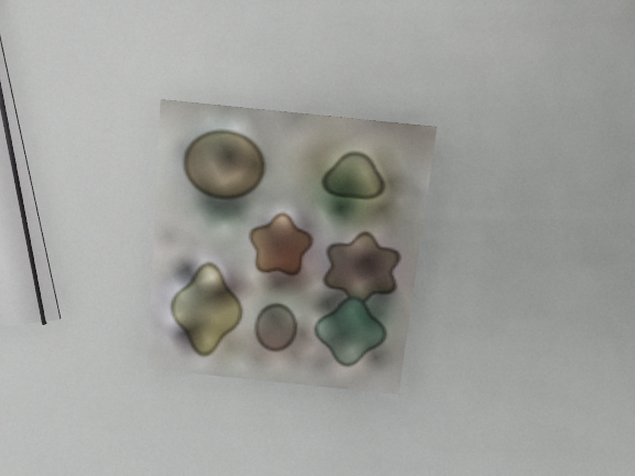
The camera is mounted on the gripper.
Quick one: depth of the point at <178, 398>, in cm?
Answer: 22.4 cm
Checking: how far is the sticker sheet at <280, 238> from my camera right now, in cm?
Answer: 20.9 cm
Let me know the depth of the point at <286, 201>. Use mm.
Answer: 206 mm
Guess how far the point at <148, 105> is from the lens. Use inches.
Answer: 8.0 in
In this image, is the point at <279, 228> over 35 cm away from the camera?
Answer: no
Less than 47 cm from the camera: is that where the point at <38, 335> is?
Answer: yes
